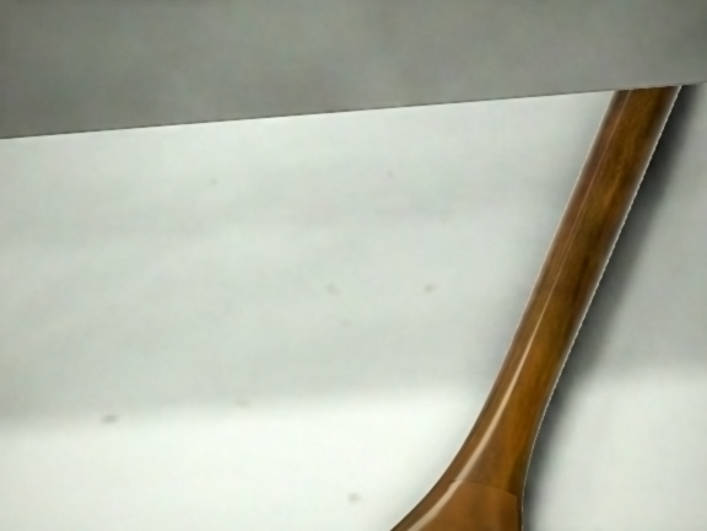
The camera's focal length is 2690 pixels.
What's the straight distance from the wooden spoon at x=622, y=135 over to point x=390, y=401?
Approximately 7.7 cm.
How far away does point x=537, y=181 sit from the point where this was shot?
Approximately 55.2 cm.
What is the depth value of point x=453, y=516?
Approximately 46.9 cm.
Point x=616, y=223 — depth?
Approximately 52.5 cm.
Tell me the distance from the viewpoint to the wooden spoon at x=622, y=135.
Approximately 54.0 cm.
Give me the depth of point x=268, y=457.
Approximately 49.7 cm.
